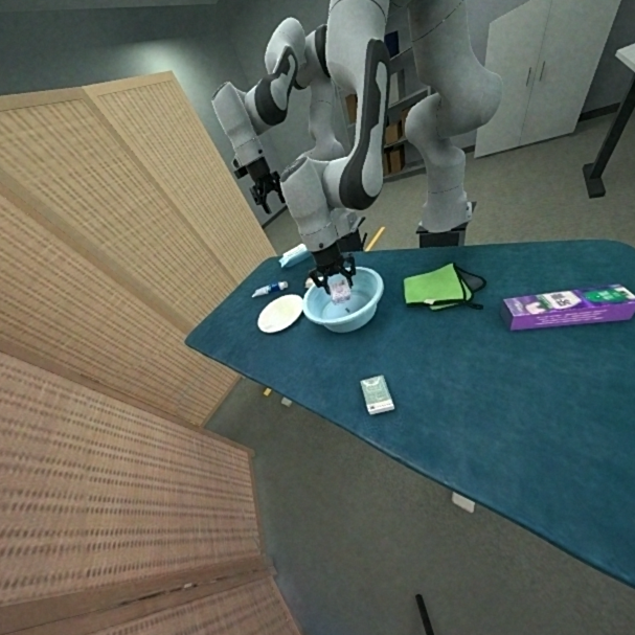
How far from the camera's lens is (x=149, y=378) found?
1.17 metres

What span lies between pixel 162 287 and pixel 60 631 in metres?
1.20

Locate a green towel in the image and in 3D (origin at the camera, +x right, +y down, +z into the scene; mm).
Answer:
[450, 279], at (382, -106, 598)

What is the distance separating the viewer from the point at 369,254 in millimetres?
891

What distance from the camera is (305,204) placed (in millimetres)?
445

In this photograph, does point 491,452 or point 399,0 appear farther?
point 399,0

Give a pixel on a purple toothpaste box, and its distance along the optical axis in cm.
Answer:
(592, 308), 39.5 cm

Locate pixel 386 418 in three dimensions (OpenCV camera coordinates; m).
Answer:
(0.145, 0.217, 0.428)

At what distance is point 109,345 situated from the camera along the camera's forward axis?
3.341 feet

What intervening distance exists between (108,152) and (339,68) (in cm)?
124.3

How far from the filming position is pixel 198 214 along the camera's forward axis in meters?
1.35

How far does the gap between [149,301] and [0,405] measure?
2.497 ft

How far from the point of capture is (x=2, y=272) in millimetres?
767

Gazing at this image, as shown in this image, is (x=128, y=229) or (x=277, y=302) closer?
(x=277, y=302)

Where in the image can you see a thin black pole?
(424, 614)

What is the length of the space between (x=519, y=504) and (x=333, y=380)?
1.203 feet

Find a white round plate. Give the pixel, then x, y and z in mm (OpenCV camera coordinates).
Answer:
(272, 317), at (-187, 4, 831)

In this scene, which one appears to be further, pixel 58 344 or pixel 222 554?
pixel 58 344

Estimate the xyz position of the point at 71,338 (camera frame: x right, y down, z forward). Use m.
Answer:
(-1.133, 0.101, 0.920)

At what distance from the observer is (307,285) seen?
886 millimetres

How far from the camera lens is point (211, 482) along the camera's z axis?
2.740 feet
